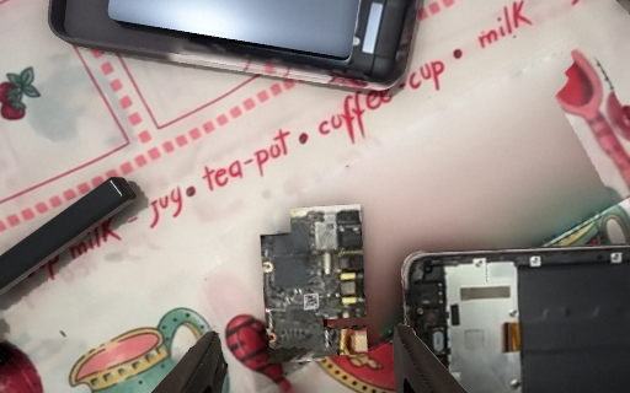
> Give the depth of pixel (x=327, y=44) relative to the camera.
Roughly 11.0 centimetres
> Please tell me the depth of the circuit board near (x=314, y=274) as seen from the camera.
Roughly 11.5 centimetres
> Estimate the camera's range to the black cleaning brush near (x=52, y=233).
Roughly 10.7 centimetres
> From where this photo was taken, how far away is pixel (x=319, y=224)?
Roughly 11.4 centimetres
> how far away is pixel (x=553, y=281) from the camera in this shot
Roughly 11.5 centimetres
